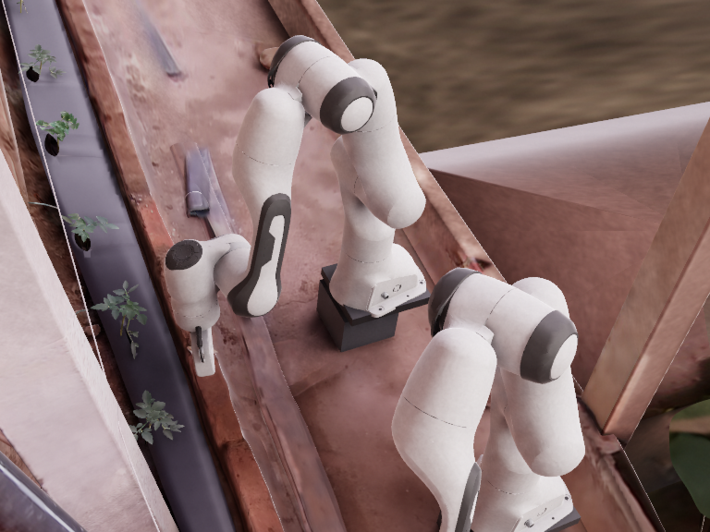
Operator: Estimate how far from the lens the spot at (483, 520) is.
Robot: ~1.8 meters
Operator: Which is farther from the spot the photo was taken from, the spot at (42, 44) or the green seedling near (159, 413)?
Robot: the spot at (42, 44)
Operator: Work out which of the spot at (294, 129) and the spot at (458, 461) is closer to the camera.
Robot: the spot at (458, 461)
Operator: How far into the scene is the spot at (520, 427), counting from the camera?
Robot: ~1.5 meters
